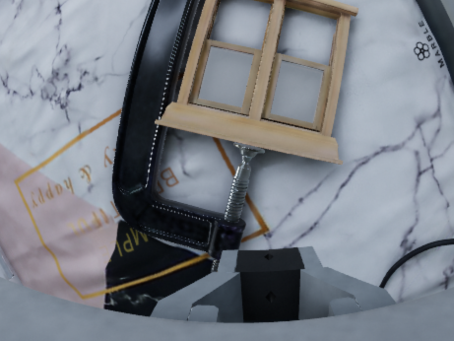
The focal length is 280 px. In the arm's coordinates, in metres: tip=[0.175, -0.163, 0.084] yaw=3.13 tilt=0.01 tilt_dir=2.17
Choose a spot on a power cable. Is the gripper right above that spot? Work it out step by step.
Power cable: at (429, 246)
Going straight down, the gripper lands at: (259, 175)
Gap right in the picture: about 0.175 m
Gap up in the picture: about -0.087 m
Picture right, in the arm's axes = (cos(yaw), sin(yaw)) = (cos(3.13), sin(3.13)) = (-1.000, 0.012)
Picture up, in the arm's axes = (-sin(yaw), cos(yaw)) = (-0.012, -1.000)
Move = gap right * picture right + gap up * picture up = 0.175 * (-1.000, 0.012) + (-0.087) * (-0.012, -1.000) = (-0.174, 0.089) m
Target = tip + move = (0.175, -0.163) + (-0.174, 0.089) = (0.001, -0.074) m
Length of the move = sqrt((-0.174)^2 + 0.089^2) = 0.195 m
Lined up (within 0.02 m)? 0.195 >= 0.02, so no
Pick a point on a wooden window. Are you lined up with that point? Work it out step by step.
Wooden window: at (264, 82)
Going straight down, the gripper lands at: (259, 175)
Gap right in the picture: about 0.007 m
Gap up in the picture: about 0.081 m
Picture right, in the arm's axes = (cos(yaw), sin(yaw)) = (cos(3.13), sin(3.13)) = (-1.000, 0.012)
Picture up, in the arm's axes = (-sin(yaw), cos(yaw)) = (-0.012, -1.000)
Move = gap right * picture right + gap up * picture up = 0.007 * (-1.000, 0.012) + 0.081 * (-0.012, -1.000) = (-0.008, -0.081) m
Target = tip + move = (0.175, -0.163) + (-0.008, -0.081) = (0.167, -0.244) m
Length of the move = sqrt((-0.008)^2 + (-0.081)^2) = 0.081 m
Lined up (within 0.02 m)? 0.081 >= 0.02, so no
